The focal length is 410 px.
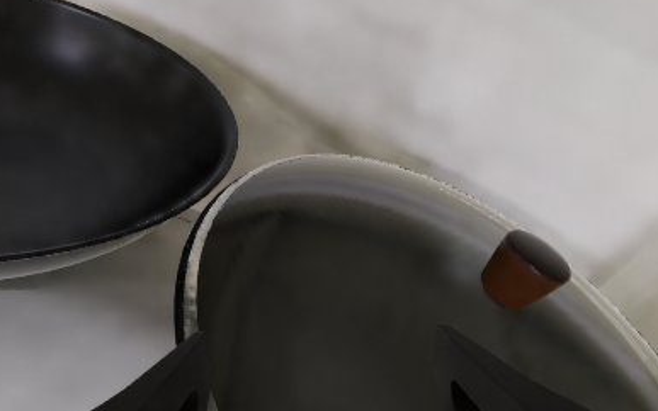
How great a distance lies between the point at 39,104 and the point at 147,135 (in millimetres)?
101

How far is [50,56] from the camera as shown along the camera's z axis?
1.244ft

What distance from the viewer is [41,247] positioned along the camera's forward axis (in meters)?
0.264

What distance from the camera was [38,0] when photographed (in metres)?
0.369

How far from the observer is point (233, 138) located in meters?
0.313

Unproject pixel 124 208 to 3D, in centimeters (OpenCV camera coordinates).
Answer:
(-16.3, 0.3, 31.5)

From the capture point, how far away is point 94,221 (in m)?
0.299

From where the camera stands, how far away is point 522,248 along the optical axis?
0.207 metres

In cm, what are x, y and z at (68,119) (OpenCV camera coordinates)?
(-24.5, -7.8, 37.3)

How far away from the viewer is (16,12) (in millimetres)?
364

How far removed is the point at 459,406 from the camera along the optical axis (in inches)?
3.87

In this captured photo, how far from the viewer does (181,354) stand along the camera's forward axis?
0.300 ft

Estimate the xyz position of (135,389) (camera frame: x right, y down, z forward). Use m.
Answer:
(-0.038, 0.036, 0.075)
